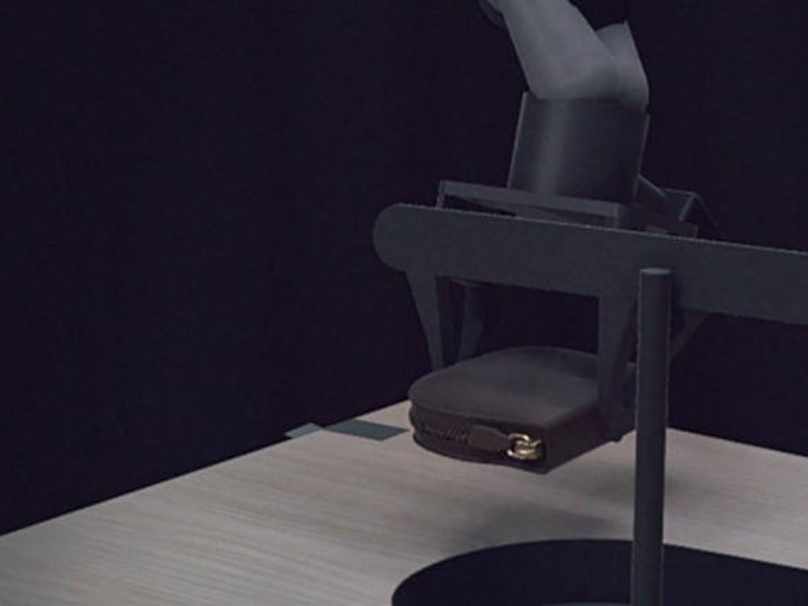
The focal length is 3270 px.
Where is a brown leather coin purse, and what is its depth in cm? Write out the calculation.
Location: (526, 421)
Endpoints: (414, 428), (597, 401)
Apparent size = √((597 − 414)² + (428 − 401)²) = 185 px
True size ≈ 8.1 cm
Depth = focal length × true size ÷ apparent size = 3270 × 8.1 ÷ 185 = 143.2 cm
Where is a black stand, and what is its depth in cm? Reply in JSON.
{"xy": [605, 567], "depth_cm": 137.9}
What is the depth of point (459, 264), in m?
1.233
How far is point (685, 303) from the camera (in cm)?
118.4
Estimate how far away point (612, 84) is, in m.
1.444
